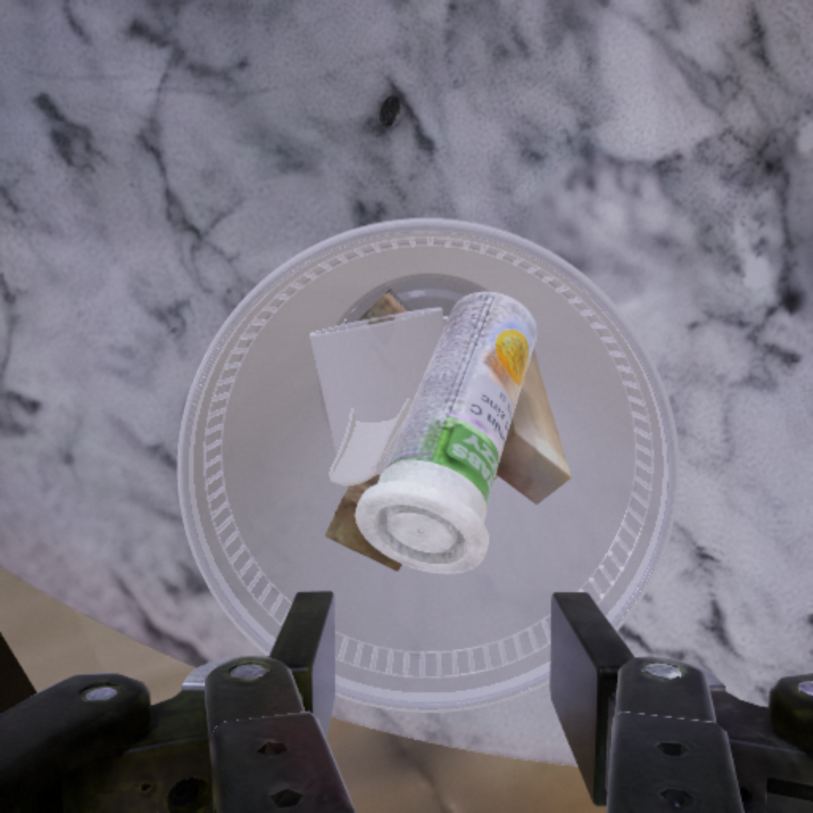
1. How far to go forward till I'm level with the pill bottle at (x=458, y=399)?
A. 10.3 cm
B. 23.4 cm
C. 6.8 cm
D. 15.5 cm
C.
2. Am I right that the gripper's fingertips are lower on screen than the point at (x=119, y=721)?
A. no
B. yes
A.
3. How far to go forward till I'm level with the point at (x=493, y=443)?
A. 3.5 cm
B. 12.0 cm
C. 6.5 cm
C.
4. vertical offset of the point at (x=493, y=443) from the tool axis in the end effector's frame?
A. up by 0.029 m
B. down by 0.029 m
A.
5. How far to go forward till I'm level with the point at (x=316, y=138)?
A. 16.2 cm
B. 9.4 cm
A.
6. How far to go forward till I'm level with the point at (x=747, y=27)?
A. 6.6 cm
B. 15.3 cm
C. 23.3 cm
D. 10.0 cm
B.
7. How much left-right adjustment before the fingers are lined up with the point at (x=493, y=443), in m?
right by 0.016 m
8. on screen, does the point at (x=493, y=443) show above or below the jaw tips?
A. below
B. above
B.
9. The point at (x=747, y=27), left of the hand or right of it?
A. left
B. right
B.
